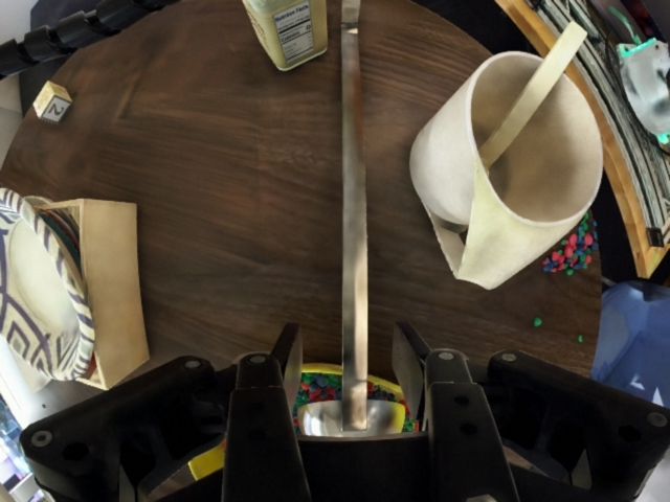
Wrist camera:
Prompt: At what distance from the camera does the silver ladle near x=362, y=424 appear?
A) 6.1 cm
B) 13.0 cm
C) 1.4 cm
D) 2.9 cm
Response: B

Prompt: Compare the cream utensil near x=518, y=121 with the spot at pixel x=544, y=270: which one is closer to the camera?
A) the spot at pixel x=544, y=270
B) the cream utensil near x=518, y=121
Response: B

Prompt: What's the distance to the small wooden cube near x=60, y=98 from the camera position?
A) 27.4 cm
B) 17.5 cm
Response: B

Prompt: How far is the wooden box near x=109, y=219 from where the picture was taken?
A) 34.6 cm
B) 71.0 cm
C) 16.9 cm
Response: C

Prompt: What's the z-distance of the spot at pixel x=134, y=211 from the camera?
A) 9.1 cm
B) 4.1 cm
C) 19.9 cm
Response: C

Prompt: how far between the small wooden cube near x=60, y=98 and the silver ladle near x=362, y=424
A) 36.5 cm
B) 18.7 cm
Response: A

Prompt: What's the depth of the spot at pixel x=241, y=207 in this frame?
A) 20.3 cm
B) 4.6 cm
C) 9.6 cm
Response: A

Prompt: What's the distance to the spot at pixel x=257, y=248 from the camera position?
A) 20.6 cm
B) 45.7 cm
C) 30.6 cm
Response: A

